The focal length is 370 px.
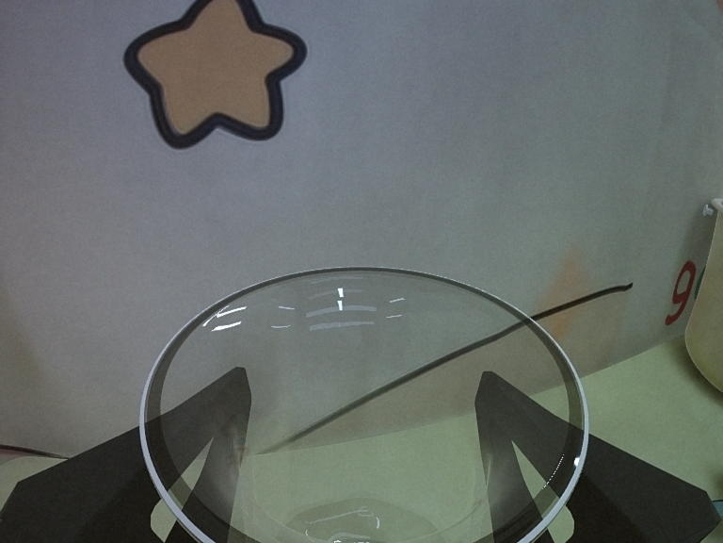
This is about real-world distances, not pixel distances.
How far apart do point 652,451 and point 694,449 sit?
0.051 meters

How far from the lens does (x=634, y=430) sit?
0.240 m

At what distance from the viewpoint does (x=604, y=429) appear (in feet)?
0.810

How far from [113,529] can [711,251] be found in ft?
1.632

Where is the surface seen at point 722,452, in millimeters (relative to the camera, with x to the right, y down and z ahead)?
(325, 163, 193)

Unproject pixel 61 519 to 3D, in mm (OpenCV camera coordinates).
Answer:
(-43, 35, 32)

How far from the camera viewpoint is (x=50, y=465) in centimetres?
19.0

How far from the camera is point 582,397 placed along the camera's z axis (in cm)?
6.1

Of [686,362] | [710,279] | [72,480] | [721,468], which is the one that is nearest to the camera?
[72,480]

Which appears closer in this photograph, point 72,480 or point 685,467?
point 72,480

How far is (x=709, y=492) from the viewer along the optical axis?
0.542ft

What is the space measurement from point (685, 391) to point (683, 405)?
1.01 inches

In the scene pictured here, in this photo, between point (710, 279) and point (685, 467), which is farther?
point (710, 279)

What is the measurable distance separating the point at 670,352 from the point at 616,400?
142 millimetres

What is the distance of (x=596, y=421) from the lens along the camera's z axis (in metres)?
0.256

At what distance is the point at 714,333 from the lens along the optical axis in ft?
0.854

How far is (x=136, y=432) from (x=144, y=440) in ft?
0.045

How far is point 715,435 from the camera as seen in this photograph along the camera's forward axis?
212 mm

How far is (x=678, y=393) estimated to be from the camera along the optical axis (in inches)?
10.57

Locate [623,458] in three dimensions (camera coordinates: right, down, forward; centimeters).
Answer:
(4.9, 3.5, 5.1)

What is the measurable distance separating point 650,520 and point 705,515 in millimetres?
11

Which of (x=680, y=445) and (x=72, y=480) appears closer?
(x=72, y=480)

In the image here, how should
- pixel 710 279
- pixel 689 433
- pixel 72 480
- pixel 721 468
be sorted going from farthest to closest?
pixel 710 279
pixel 689 433
pixel 721 468
pixel 72 480
